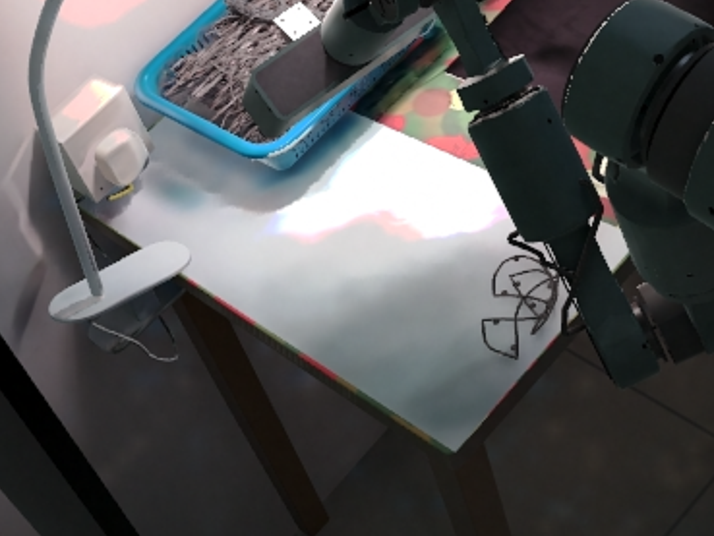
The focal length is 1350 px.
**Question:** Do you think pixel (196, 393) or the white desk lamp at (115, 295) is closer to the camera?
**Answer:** The white desk lamp at (115, 295)

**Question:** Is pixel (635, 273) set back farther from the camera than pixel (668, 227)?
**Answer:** Yes

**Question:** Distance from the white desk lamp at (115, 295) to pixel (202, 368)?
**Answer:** ~0.39 metres

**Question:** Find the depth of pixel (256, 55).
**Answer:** ~1.32 metres

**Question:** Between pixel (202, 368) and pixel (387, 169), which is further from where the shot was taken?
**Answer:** Pixel (202, 368)

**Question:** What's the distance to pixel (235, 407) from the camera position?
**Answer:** ~1.65 metres

